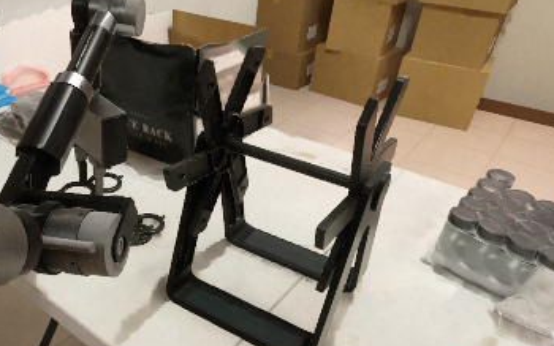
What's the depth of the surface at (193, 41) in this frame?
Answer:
1223 mm.
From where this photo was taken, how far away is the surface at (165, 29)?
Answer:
1210 mm.
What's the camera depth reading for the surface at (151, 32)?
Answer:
1160 mm.
